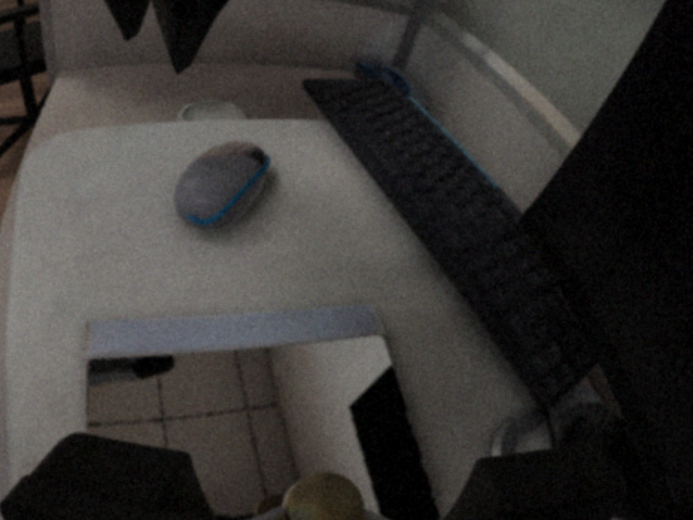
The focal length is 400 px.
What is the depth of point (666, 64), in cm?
13.9
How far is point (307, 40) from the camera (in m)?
0.60
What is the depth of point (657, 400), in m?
0.16
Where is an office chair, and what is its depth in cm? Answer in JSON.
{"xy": [0, 69], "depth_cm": 94.8}
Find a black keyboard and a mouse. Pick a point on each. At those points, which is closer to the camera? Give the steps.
Black keyboard: at (431, 184), depth ≈ 36.8 cm
Mouse: at (198, 197), depth ≈ 28.2 cm
Depths: 28.2 < 36.8
Closer to the camera: mouse
